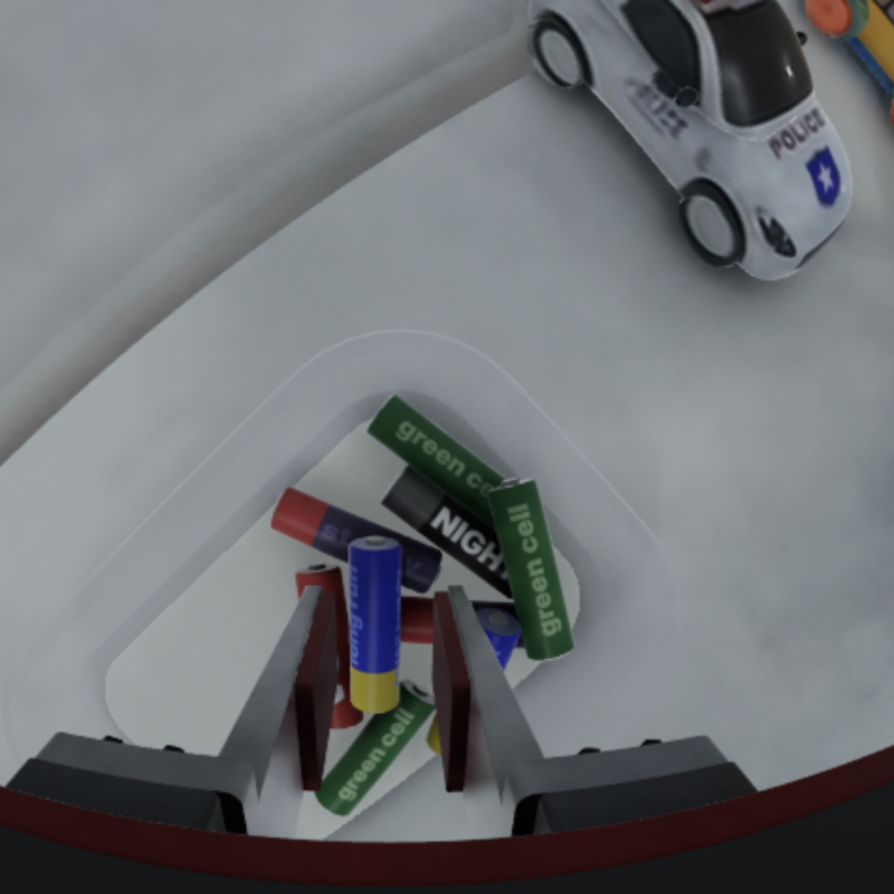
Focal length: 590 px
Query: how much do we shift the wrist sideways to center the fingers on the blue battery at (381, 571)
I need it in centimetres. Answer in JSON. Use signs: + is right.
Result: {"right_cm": -0.1}
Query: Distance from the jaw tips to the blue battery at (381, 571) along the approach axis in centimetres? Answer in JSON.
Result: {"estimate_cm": 2.0}
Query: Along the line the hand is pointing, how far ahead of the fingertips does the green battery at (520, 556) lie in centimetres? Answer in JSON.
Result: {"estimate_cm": 2.1}
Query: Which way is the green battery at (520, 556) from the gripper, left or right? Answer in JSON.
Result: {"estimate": "right"}
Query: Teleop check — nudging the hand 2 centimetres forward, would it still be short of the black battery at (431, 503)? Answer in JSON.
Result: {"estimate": true}
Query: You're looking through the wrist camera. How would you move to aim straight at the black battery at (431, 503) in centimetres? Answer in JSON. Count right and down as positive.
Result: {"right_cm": 1.3, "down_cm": -2.3}
